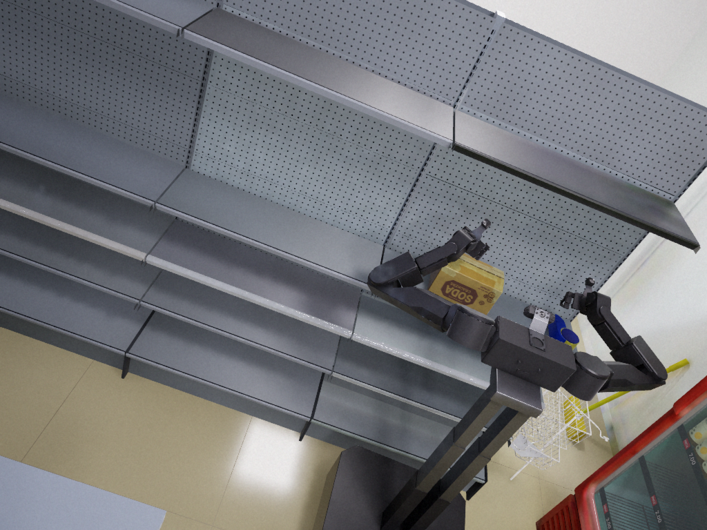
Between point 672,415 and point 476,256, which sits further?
point 672,415

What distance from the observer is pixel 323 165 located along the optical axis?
7.535ft

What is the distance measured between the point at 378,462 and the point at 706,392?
134.4 centimetres

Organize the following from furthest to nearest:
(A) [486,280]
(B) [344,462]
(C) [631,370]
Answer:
1. (B) [344,462]
2. (A) [486,280]
3. (C) [631,370]

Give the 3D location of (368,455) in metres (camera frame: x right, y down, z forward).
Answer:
(0.067, 0.854, 2.495)

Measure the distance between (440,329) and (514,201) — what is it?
75.3cm

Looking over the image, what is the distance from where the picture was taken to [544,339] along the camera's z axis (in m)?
1.745

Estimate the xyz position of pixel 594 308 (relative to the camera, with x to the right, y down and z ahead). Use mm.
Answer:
(875, 156, 2014)

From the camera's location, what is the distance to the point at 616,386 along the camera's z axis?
180.7cm

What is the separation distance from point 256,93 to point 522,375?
142.2 centimetres

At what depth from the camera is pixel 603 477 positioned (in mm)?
2474

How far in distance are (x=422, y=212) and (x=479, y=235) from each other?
0.395m

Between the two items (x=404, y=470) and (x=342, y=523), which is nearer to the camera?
(x=342, y=523)

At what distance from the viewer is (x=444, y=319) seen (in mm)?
1772

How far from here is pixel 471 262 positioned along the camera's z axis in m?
2.225

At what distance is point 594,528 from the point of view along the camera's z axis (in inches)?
94.45

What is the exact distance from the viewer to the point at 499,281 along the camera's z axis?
220.2cm
